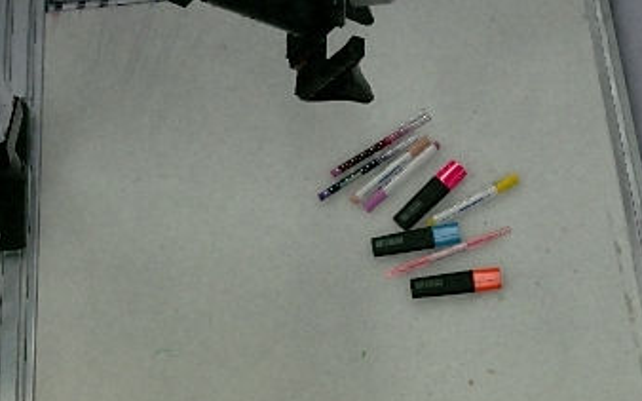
(1) How far into the scene is the spot at x=549, y=23, counting from the camera?
Solution: approximately 1.84m
(2) Distance of the black highlighter pen seen at x=424, y=284 from the lens?
Solution: approximately 1.68m
(3) Need depth of the spot at x=223, y=141 from the camera.
Solution: approximately 1.80m
(4) I want to know how far the spot at x=162, y=37 is from the camera.
Solution: approximately 1.88m
(5) distance camera the spot at x=428, y=316
Solution: approximately 1.67m
